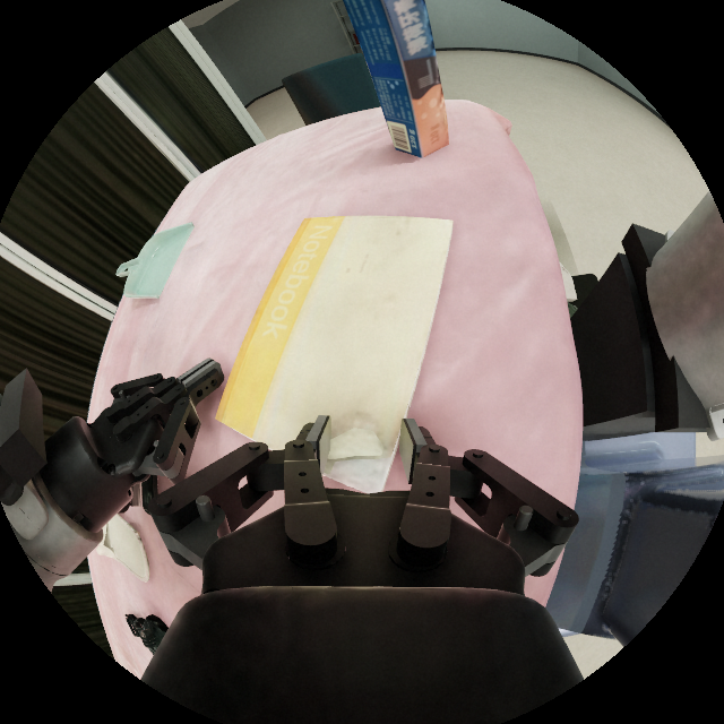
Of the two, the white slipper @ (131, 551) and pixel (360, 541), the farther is the white slipper @ (131, 551).
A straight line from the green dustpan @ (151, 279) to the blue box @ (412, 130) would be 457 mm long.
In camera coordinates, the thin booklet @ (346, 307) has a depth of 193 mm.
